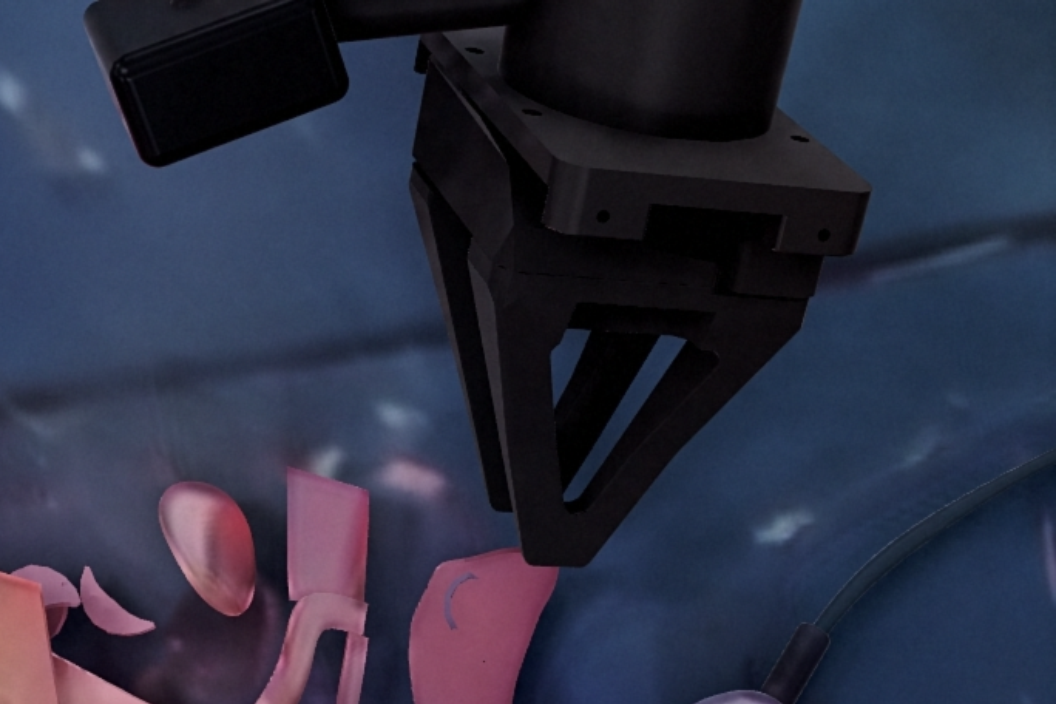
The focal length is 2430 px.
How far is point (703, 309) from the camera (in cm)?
47.7
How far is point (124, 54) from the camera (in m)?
0.441
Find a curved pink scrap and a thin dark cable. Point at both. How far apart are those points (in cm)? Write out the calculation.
Curved pink scrap: pixel (454, 683), depth ~ 54.8 cm
Thin dark cable: pixel (863, 575), depth ~ 55.6 cm
Difference across the image ~ 9.7 cm
Depth difference = 55.6 - 54.8 = 0.8 cm
Straight-line distance = sqrt(difference across the image**2 + depth difference**2) = sqrt(9.7**2 + 0.8**2) = 9.7 cm
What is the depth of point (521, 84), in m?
0.475
